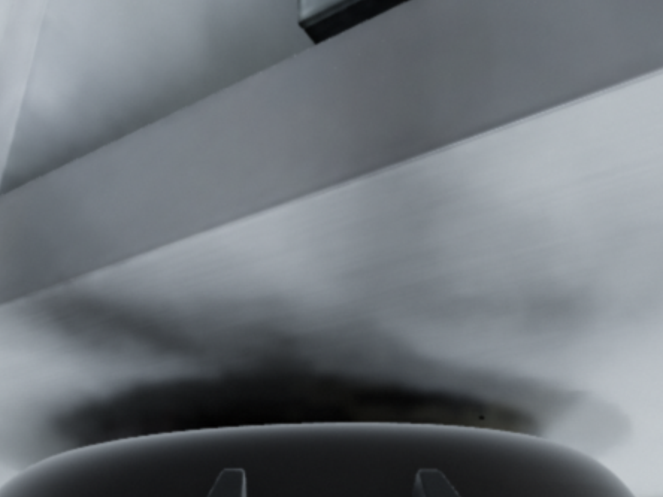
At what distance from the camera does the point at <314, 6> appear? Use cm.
From the lens, the point at <314, 6> is about 22.0 cm away.
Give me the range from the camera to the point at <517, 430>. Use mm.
From the lens, the point at <517, 430> is about 303 mm away.
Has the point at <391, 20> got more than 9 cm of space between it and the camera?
Yes.
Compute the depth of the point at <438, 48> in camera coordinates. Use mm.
The point at <438, 48> has a depth from the camera of 121 mm.
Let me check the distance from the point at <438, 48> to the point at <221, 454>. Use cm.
The distance separating the point at <438, 48> and the point at <221, 454> is roughly 12.6 cm.
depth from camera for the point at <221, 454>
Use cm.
Relative to the camera, the point at <221, 454> sits at a depth of 18.3 cm.
